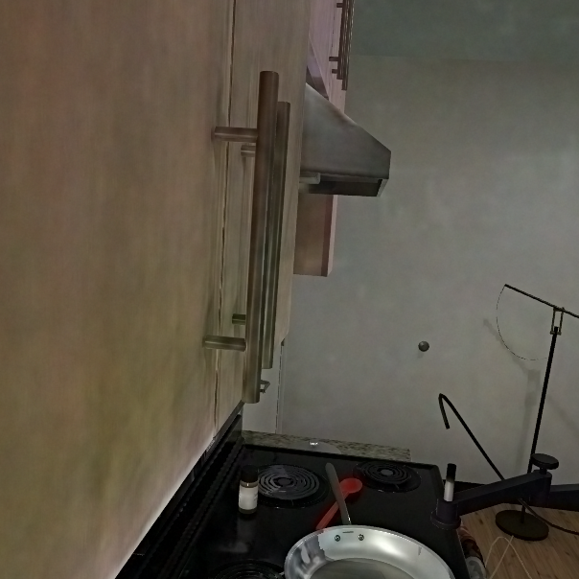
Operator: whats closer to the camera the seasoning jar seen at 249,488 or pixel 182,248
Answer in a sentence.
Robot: Of the seasoning jar seen at 249,488 and pixel 182,248, the camera is closer to pixel 182,248.
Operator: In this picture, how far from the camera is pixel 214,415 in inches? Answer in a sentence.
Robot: Pixel 214,415 sits 16.5 inches from the camera.
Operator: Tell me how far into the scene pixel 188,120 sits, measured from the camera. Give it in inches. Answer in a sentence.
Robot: Pixel 188,120 has a depth from the camera of 12.0 inches.
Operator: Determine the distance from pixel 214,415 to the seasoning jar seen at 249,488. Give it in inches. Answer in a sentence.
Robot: The real-world distance between pixel 214,415 and the seasoning jar seen at 249,488 is approximately 37.5 inches.
